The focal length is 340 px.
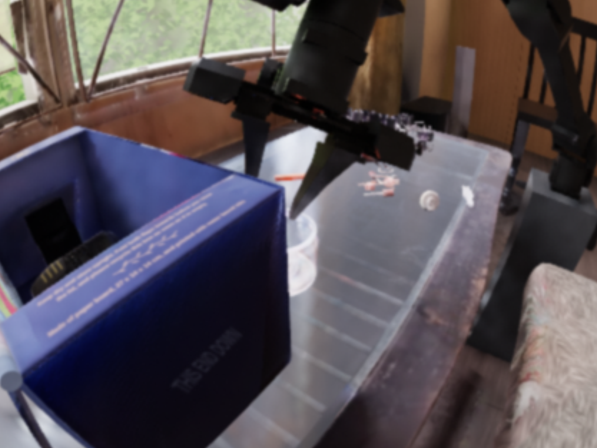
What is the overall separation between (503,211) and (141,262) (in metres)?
1.413

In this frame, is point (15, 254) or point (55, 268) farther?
point (15, 254)

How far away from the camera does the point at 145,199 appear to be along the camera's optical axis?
0.254 metres

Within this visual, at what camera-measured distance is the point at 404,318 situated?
0.881 ft

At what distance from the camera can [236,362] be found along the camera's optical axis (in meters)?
0.171

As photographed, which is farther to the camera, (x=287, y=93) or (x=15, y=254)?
(x=15, y=254)

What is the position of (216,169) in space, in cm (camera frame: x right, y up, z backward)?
(-4.5, 3.0, -18.2)

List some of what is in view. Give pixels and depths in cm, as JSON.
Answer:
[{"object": "blue open cardboard box", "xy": [185, 317], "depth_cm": 12.7}, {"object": "pale grey upright panel", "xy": [467, 76], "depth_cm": 117.9}]

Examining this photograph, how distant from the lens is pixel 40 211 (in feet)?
0.829

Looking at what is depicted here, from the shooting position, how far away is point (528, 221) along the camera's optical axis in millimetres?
513

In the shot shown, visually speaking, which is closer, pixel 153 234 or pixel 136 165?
pixel 153 234

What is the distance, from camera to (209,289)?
0.445ft

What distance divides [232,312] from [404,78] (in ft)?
5.110

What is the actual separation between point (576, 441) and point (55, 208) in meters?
0.573

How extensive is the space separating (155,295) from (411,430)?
182mm

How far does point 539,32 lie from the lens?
0.301 meters

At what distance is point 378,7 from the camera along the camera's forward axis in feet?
0.741

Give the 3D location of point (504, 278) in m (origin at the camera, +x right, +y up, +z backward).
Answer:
(0.417, -0.107, -0.587)
